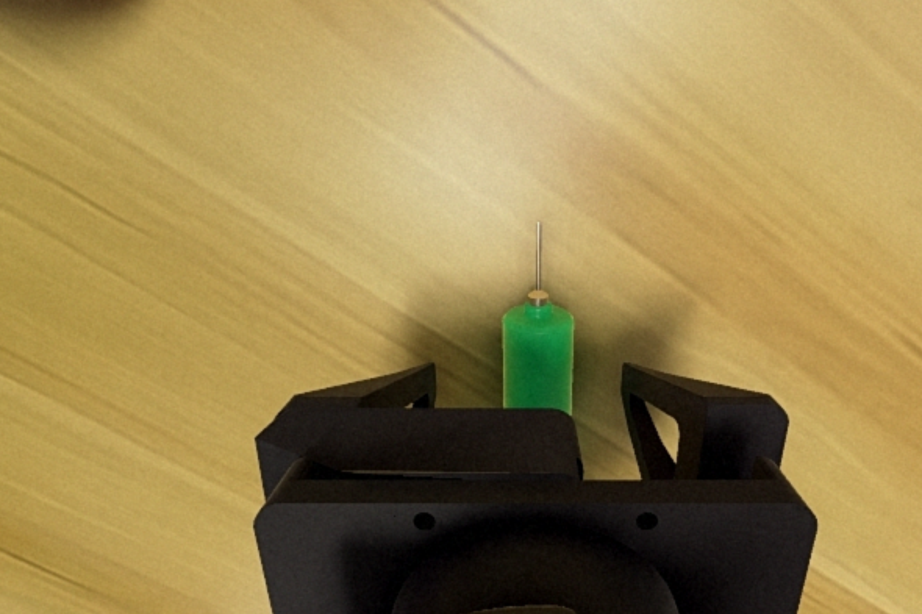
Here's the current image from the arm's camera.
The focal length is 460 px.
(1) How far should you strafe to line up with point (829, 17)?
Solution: Right 10.9 centimetres
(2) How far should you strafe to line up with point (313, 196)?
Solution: Left 8.9 centimetres
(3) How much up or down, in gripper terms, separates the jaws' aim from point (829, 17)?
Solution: Up 13.6 centimetres
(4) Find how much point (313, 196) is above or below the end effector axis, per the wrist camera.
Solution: Up 7.1 centimetres
